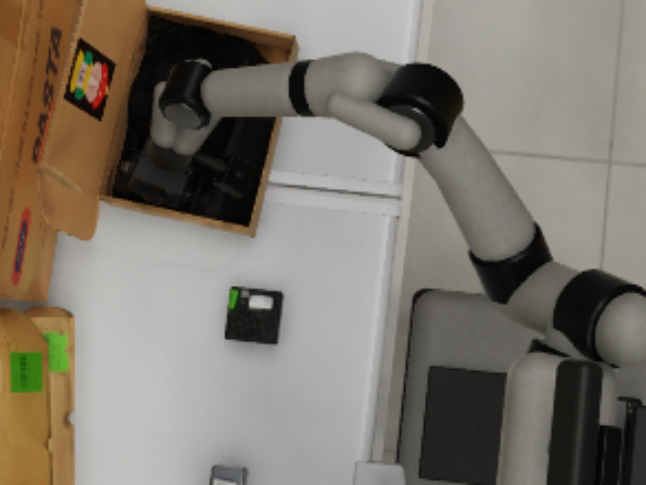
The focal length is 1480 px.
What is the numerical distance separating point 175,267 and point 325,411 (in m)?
0.278

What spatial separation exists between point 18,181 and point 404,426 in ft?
3.543

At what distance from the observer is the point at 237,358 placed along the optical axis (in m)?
1.968

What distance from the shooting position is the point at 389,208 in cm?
197.4

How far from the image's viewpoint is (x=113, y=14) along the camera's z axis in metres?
1.859

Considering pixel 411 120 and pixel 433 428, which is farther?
pixel 433 428

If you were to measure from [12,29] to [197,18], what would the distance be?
0.326 metres

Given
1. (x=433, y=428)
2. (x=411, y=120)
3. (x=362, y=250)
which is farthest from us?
(x=433, y=428)

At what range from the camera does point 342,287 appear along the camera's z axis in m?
1.967

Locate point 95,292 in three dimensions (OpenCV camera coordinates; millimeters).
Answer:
(-306, 67, 1992)

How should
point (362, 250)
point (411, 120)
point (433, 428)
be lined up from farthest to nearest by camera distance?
point (433, 428) > point (362, 250) > point (411, 120)

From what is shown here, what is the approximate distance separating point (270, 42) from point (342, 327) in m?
0.395

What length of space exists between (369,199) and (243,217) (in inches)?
6.69

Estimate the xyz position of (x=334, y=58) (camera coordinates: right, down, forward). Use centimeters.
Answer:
(1.2, -20.0, 160.6)

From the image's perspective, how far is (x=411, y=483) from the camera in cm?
261.2

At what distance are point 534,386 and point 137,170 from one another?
590 mm

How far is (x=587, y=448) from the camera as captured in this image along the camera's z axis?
4.635ft

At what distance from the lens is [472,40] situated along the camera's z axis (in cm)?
288.8

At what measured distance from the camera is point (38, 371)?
188.2 cm

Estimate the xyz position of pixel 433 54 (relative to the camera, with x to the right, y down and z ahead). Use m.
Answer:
(0.216, -0.370, 2.891)

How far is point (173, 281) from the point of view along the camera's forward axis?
6.515 feet

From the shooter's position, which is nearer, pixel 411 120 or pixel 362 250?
pixel 411 120
